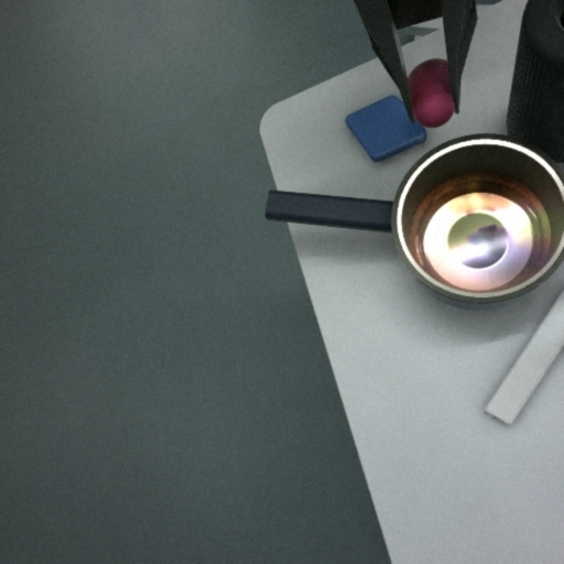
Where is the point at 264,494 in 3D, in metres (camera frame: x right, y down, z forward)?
(-0.040, 0.493, 1.396)

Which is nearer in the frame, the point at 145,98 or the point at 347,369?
the point at 347,369

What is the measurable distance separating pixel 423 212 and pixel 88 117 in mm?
1393

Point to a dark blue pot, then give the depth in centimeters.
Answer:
(475,256), 62.5 centimeters

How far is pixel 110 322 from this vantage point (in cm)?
160.4

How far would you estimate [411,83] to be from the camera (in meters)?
0.47

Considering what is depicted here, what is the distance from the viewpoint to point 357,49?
1563mm

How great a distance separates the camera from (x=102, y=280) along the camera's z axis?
1637 mm

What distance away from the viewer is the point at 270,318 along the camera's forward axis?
1.48 metres

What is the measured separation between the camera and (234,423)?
4.762 ft

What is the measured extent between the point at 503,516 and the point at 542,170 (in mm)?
331

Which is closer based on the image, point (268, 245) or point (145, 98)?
point (268, 245)

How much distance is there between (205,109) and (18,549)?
125.9cm

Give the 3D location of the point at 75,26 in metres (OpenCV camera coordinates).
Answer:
(-0.637, -0.786, 1.849)

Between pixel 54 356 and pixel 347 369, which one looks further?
pixel 54 356

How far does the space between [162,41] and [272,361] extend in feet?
3.26

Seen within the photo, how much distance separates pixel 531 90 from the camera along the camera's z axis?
523 millimetres

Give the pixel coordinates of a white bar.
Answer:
(548, 349)

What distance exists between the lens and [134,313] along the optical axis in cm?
158.9
